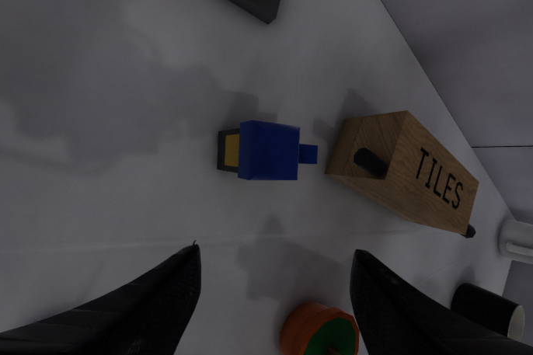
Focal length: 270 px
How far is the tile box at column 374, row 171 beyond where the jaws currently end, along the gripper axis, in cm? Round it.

About 14 centimetres.

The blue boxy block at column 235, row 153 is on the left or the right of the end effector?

Left.

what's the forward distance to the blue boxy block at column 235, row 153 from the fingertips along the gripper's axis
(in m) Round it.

About 0.11 metres.

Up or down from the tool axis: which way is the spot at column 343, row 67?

Up.

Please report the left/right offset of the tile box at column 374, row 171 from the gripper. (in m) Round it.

Right 0.09 metres.

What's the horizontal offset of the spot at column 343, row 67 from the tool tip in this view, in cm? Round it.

Right 8 centimetres.

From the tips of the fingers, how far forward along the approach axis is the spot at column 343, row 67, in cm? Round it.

About 25 centimetres.

